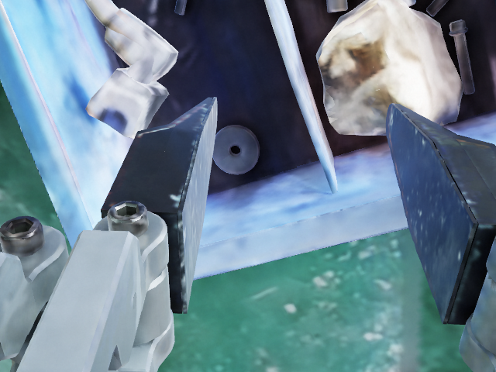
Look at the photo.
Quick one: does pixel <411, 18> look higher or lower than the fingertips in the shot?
Pixel <411, 18> is higher in the shot.
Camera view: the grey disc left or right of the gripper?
It's left for the grey disc.
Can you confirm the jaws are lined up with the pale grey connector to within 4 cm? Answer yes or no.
no
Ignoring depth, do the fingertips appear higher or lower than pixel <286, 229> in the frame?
In the frame, the fingertips appear higher than pixel <286, 229>.
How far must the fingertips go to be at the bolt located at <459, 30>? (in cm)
Something like 17.7 cm.
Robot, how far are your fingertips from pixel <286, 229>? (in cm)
About 9.9 cm from pixel <286, 229>.
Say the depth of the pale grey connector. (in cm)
Looks like 21.6 cm.
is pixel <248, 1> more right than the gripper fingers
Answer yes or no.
no
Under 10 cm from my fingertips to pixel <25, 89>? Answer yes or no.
no
